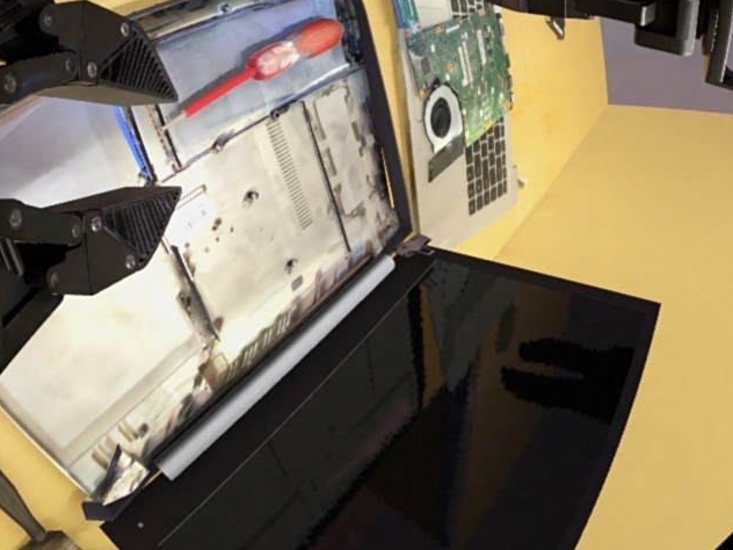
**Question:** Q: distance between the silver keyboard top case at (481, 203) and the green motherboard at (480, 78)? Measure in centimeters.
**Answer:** 14.6

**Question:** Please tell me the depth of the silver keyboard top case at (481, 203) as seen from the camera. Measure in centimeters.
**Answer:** 55.3

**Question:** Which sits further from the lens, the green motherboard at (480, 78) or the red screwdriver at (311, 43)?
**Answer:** green motherboard

